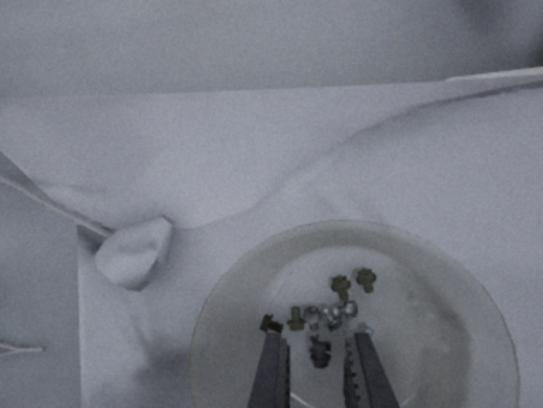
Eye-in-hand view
**Out of the surface at (x=306, y=27) and the surface at (x=184, y=206), which one is the farther away?**
surface at (x=306, y=27)

**From the camera, how far is the loose grey screws at (x=318, y=361) in inches? Number only.**
5.0

**For this photo, is the surface at (x=468, y=2) or the surface at (x=364, y=276) closer to the camera?**
surface at (x=364, y=276)

**How far does the surface at (x=458, y=109) lie from the point of view of this shot in inches? Number only.**
4.9

**Say which is more distant from the camera: the surface at (x=246, y=156) or the surface at (x=47, y=337).**
surface at (x=47, y=337)

**Estimate how far the surface at (x=246, y=156) lies from the surface at (x=306, y=27) in the physical scene. Give it in inches. Number only.**
3.4

